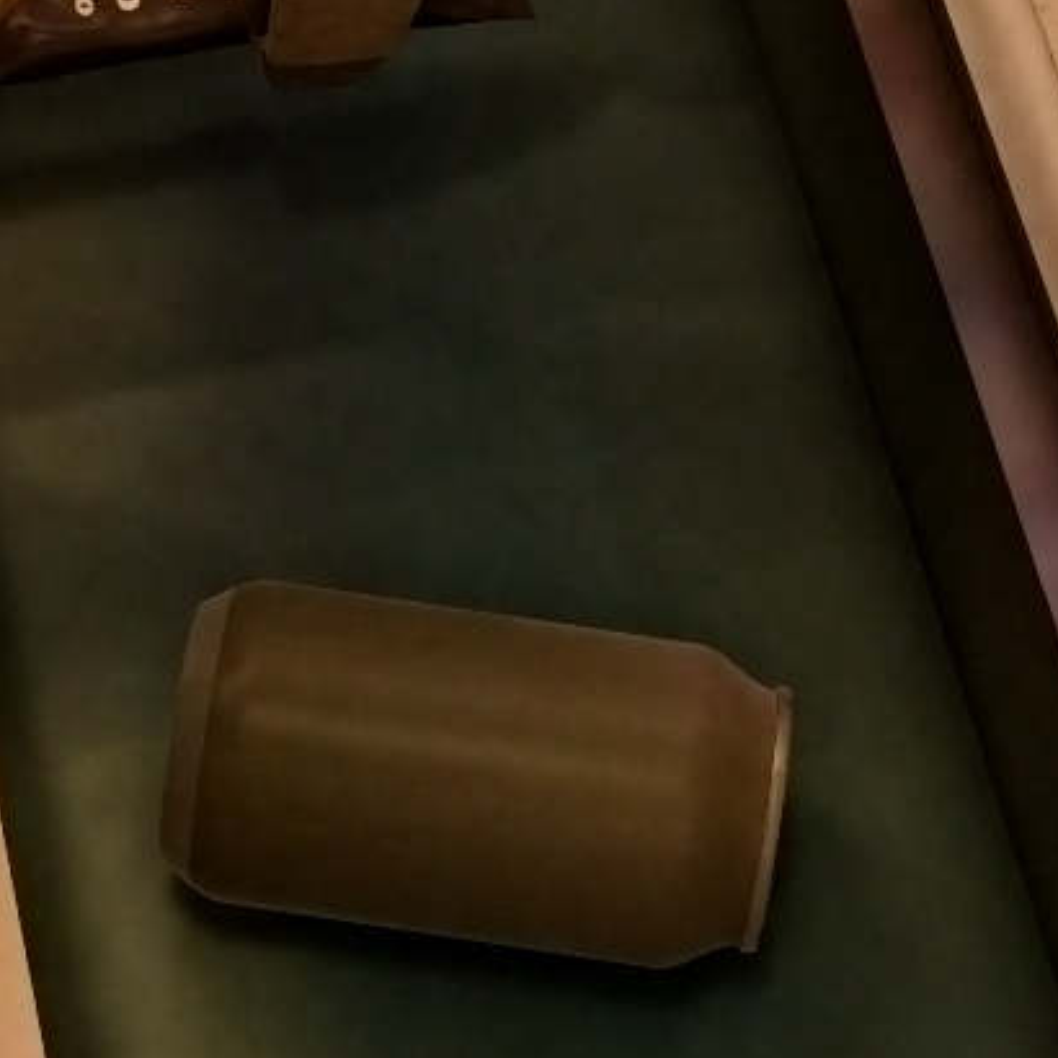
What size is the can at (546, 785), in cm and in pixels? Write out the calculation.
Actual size ≈ 12.2 cm
Edges: (170, 729), (779, 821)
Size in the image = √((779 − 170)² + (821 − 729)²) = 616 px
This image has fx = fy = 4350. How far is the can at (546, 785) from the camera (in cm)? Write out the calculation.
Distance from the camera = focal length × actual size ÷ size in the image = 4350 × 12.2 ÷ 616 = 86.2 cm
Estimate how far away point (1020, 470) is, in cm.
86.9
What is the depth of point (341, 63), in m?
0.91
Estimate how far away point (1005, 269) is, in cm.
89.0
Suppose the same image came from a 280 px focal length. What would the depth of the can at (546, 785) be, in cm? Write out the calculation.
Distance from the camera = focal length × actual size ÷ size in the image = 280 × 12.2 ÷ 616 = 5.5 cm
